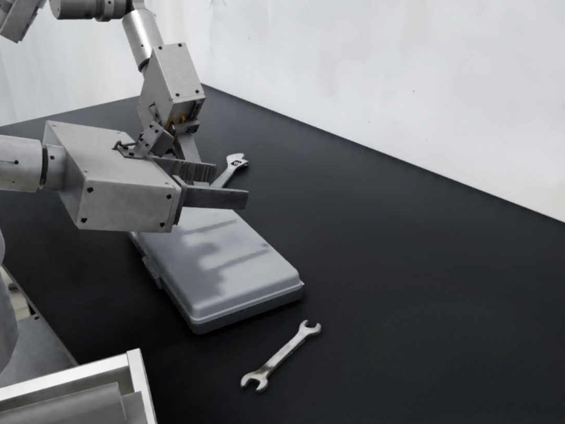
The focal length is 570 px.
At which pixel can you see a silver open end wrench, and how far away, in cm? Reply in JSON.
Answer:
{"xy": [306, 331], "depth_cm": 56.4}

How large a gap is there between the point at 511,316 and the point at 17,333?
51.5 centimetres

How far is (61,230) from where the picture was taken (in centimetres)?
75.1

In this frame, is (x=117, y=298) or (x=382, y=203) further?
(x=382, y=203)

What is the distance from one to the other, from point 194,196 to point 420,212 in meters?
0.361

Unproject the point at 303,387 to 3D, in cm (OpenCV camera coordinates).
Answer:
(1.9, 15.6, 50.6)

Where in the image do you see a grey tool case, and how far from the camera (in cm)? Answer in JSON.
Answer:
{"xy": [234, 259], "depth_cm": 61.8}

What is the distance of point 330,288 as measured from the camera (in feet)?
2.082

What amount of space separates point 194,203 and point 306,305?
0.164 meters

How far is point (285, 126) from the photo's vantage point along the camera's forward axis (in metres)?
1.090

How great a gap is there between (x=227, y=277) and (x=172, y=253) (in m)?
0.079

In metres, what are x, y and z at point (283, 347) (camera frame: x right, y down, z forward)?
(0.000, 0.129, 0.544)

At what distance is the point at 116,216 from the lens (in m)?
0.476

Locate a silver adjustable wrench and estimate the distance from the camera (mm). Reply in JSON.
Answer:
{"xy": [234, 163], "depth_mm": 921}

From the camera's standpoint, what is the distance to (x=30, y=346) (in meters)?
0.999

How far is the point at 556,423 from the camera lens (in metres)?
0.471

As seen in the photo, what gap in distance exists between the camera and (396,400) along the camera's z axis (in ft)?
1.615

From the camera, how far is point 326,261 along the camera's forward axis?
0.683 metres

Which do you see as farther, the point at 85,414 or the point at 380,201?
the point at 380,201

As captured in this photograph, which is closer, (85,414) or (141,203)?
(85,414)
